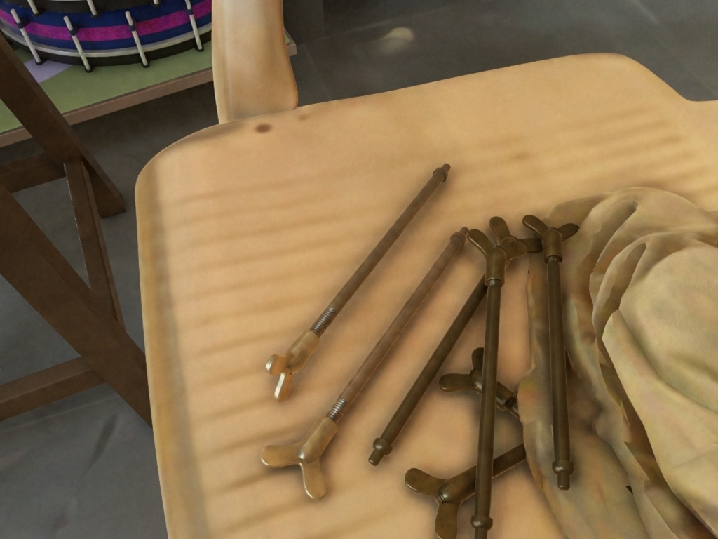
Does the dark tension rod at (442, 349) appear closer to the camera than the stool at (98, 315) in this picture? Reply YES or NO. YES
camera to the bronze wing nut at (273, 456) distance pls
In inches, please. 10.5 inches
What distance separates point (713, 46) from the camera (inches)? 42.2 inches
What is the true 3D distance from the dark tension rod at (442, 349) to the metal tension rod at (399, 325) (inches)? 0.9 inches
